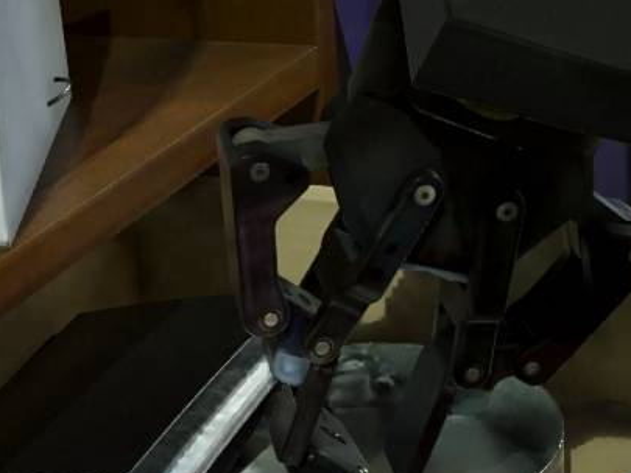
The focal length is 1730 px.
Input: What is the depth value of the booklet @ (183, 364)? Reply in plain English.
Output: Looks like 21.6 inches.
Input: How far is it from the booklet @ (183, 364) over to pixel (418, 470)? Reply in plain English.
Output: Best guess: 3.2 inches.
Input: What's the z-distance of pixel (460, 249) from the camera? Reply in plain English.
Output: Estimated at 20.0 inches.
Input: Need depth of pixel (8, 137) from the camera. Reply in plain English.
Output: That's 18.9 inches.
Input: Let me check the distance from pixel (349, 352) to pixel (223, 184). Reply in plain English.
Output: About 5.8 inches apart.
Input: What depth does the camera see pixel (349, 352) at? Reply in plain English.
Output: Roughly 24.8 inches.
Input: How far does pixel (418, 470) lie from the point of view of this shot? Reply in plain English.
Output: Roughly 21.3 inches.
